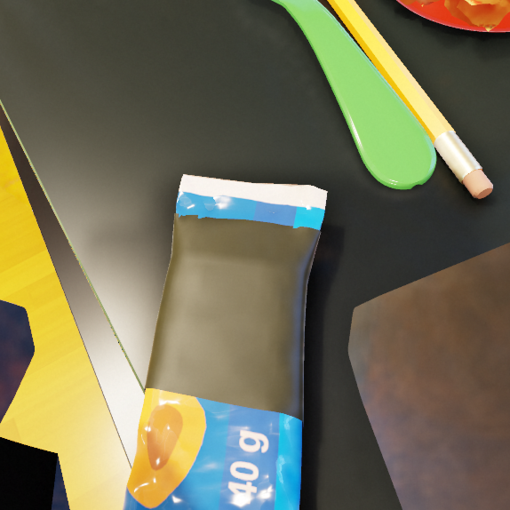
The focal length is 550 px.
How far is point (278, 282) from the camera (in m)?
0.149
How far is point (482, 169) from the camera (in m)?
0.172
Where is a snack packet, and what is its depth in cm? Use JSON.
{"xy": [247, 468], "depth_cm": 12.6}
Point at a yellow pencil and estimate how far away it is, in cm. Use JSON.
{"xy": [425, 115], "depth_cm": 18.5}
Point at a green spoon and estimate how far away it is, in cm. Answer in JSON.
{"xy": [379, 142], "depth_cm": 18.1}
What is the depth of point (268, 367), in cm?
13.8
